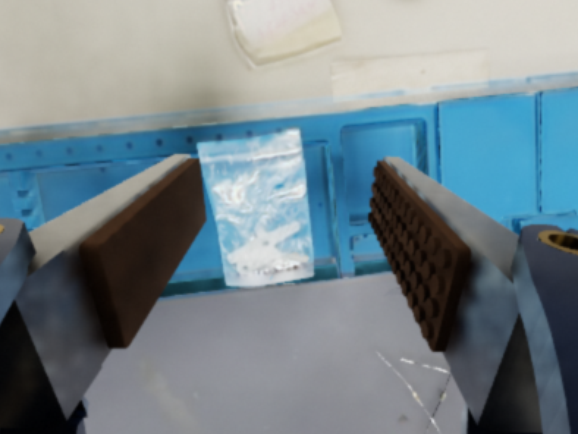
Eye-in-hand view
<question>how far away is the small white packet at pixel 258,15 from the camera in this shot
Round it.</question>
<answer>Roughly 13 cm</answer>
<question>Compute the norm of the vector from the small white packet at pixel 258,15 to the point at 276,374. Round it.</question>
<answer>Roughly 15 cm</answer>
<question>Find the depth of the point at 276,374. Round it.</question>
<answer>Roughly 14 cm</answer>
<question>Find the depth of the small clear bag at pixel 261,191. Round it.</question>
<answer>Roughly 13 cm</answer>
